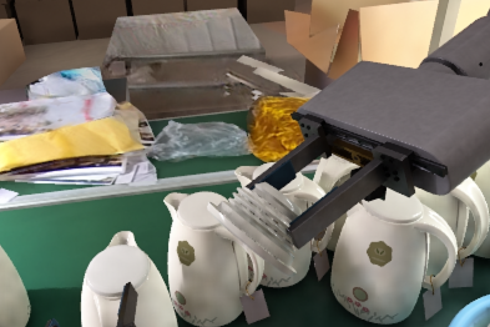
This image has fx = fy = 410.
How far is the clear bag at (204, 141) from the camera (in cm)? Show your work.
Physical size ≈ 27.0 cm
Edges: (155, 141), (249, 141)
Size in the image = 249 − 155 = 94 px
Depth = focal length × physical size / size in the image = 410 × 27.0 / 94 = 117.8 cm
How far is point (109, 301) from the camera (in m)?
0.522
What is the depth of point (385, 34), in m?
1.347
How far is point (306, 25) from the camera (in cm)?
185.3
